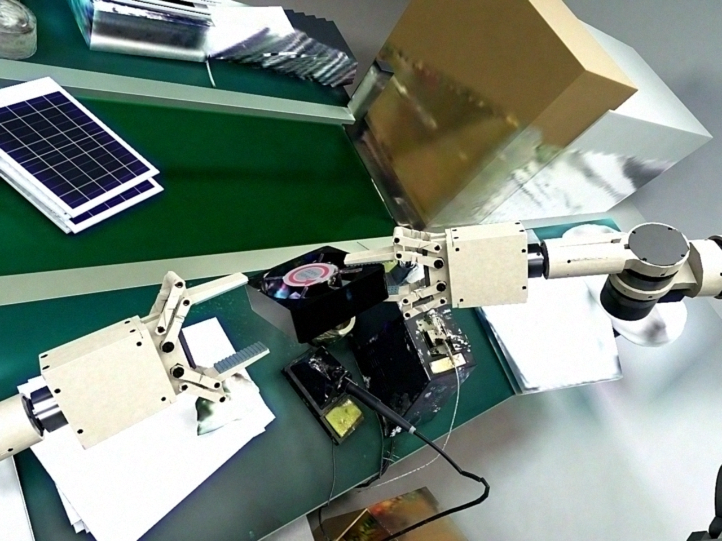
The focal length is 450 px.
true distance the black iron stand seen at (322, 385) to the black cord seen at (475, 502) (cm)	28.1
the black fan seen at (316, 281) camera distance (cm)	47.8
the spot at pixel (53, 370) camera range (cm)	34.9
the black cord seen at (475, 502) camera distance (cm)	58.5
